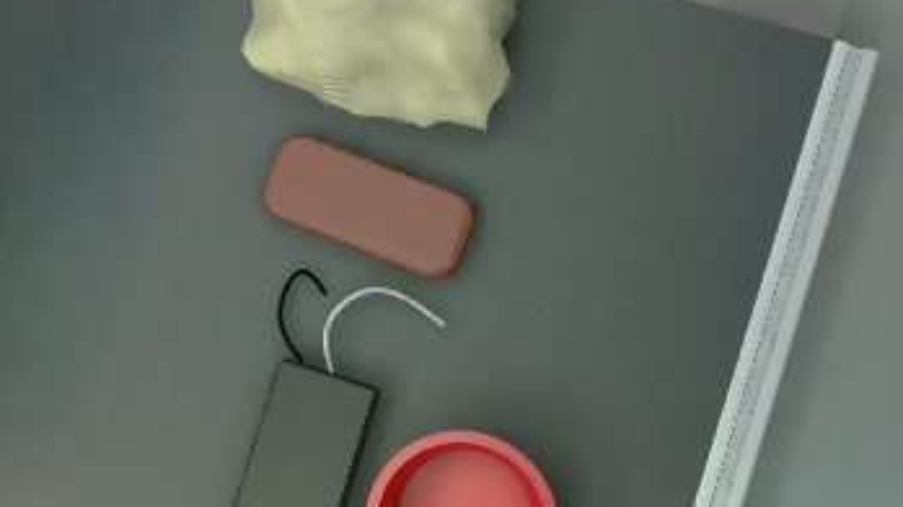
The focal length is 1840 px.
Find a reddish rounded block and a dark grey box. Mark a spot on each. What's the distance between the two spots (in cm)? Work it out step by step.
Reddish rounded block: at (304, 169), depth ≈ 121.8 cm
Dark grey box: at (291, 430), depth ≈ 119.7 cm
Gap in the image plane ≈ 17.0 cm
Depth gap = 121.8 - 119.7 = 2.1 cm
Straight-line distance = sqrt(gap in the image plane^2 + depth gap^2) = sqrt(17.0^2 + 2.1^2) = 17.1 cm
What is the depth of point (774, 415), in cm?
121.4
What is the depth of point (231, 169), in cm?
124.3
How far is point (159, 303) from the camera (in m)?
1.24
